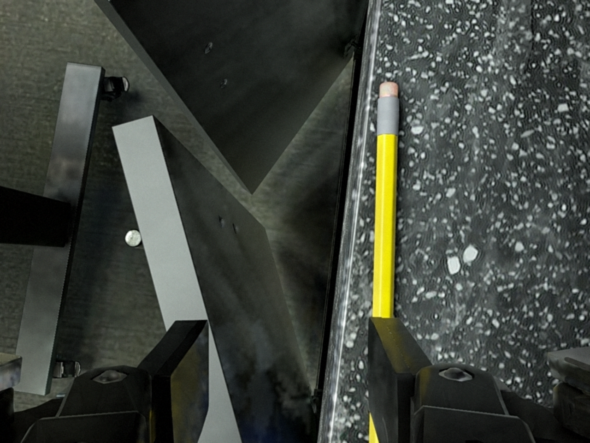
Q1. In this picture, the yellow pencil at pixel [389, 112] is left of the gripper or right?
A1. right

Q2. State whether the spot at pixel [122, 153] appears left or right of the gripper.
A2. Pretty sure it's left.

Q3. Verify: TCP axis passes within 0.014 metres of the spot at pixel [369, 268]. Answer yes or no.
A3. No.

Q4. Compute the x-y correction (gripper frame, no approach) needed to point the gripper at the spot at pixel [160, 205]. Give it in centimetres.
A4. Move 5.8 centimetres left and 3.0 centimetres up.

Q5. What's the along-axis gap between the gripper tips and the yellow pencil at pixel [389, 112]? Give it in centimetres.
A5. The yellow pencil at pixel [389, 112]: 7.3 centimetres.

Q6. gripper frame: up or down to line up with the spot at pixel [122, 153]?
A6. You'd move up.

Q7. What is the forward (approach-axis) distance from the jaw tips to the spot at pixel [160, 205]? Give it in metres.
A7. 0.116 metres forward.

